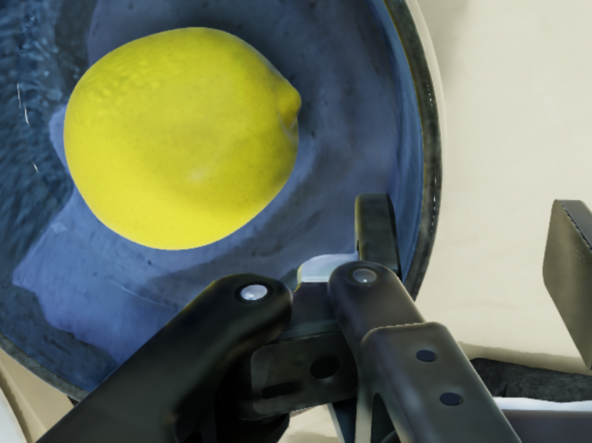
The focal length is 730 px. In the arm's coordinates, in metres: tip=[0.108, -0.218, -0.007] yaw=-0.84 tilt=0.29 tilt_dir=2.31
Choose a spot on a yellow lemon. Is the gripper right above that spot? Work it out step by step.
Yellow lemon: pixel (171, 151)
Going straight down, the gripper lands at: (498, 136)
Gap right in the image: about -0.080 m
Gap up in the image: about 0.007 m, ignoring height (the point only appears below the landing spot because of the viewpoint)
Image right, in the arm's axes = (cos(yaw), sin(yaw)) = (cos(-0.84), sin(-0.84)) = (0.667, -0.745)
Image up, in the arm's axes = (-sin(yaw), cos(yaw)) = (0.745, 0.667)
Move = gap right * image right + gap up * image up = -0.080 * (0.667, -0.745) + 0.007 * (0.745, 0.667) = (-0.048, 0.064) m
New position = tip + move = (0.108, -0.218) + (-0.048, 0.064) = (0.060, -0.154) m
Length of the move = sqrt((-0.048)^2 + 0.064^2) = 0.080 m
Lined up (within 0.02 m)? 0.080 >= 0.02, so no
